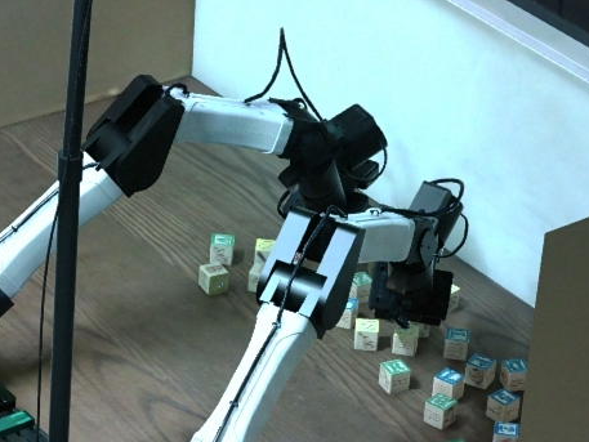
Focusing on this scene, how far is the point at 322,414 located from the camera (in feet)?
13.24

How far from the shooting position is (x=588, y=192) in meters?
4.14

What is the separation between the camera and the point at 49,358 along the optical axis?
13.460 feet

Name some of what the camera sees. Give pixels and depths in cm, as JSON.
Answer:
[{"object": "yellow topped block", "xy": [406, 339], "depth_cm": 415.7}, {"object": "toy block", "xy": [500, 410], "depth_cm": 403.5}, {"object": "alphabet block", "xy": [478, 366], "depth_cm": 410.3}, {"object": "letter block", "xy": [436, 409], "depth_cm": 401.5}]

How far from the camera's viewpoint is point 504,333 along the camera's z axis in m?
4.24

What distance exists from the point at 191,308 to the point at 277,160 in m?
0.44

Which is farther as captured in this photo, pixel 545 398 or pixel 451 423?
pixel 451 423

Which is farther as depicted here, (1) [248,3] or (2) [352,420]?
(1) [248,3]

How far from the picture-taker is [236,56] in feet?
15.44

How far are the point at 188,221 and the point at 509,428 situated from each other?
66.7 cm

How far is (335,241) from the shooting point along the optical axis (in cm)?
370.9

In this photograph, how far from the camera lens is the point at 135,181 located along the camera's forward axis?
395.9cm

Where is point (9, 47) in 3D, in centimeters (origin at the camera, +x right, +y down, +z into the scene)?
(-40.9, -25.0, 457.5)

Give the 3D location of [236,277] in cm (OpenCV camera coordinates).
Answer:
(-7.9, 7.7, 431.2)

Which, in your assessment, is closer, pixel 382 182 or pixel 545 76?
pixel 545 76

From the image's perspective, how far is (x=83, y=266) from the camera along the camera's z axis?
14.138 feet

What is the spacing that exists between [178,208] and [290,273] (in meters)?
0.77

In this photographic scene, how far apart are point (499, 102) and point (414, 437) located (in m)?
0.51
